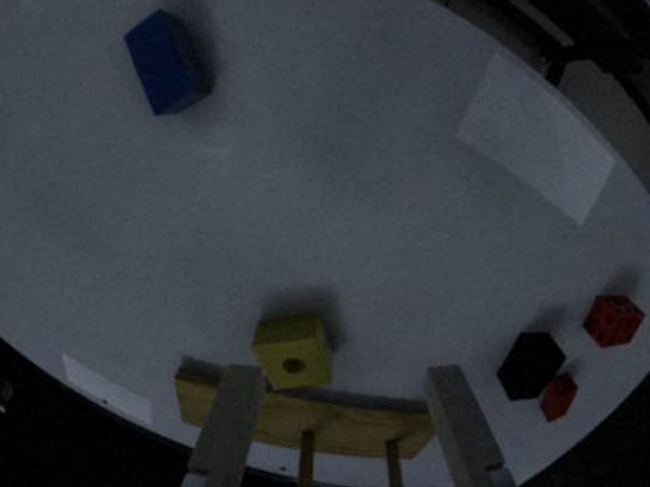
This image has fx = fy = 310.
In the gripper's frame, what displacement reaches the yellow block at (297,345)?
3.2 cm left, 2.6 cm down and 6.7 cm forward.
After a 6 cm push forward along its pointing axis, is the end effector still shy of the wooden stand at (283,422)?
Yes.
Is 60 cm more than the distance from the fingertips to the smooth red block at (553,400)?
Yes.
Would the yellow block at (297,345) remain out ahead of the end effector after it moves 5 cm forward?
Yes.
